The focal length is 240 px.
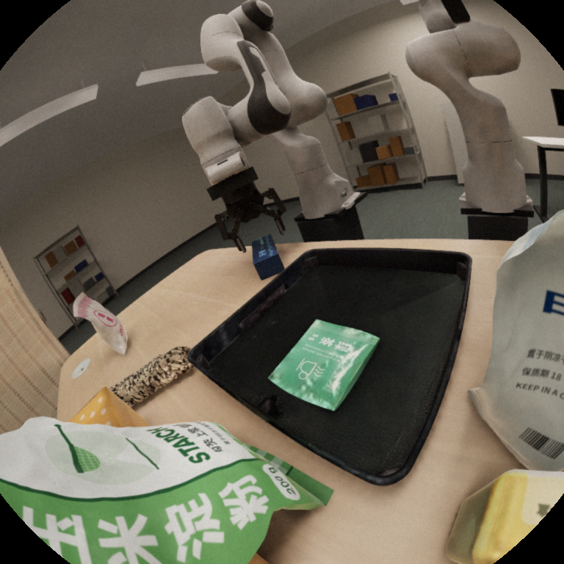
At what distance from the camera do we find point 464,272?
0.791ft

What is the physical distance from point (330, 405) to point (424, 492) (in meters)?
0.110

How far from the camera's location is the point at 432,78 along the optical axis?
0.290 meters

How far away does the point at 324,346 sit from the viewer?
0.250m

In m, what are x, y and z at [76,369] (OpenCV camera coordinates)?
(-0.543, 0.230, 0.452)

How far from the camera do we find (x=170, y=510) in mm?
68

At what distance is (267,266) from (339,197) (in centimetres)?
35.6

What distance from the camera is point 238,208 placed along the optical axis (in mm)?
479

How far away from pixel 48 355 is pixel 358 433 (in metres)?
0.892

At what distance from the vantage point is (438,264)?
0.275 m

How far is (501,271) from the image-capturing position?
6.8 cm

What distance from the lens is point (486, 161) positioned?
1.008ft

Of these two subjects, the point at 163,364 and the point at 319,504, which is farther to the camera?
the point at 163,364

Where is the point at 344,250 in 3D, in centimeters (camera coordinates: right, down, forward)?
(9.9, -4.9, 37.4)

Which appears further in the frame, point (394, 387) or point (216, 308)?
point (216, 308)

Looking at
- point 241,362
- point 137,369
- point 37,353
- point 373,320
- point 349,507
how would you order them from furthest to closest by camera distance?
1. point 37,353
2. point 137,369
3. point 241,362
4. point 373,320
5. point 349,507

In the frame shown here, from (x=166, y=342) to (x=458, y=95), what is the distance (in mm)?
730
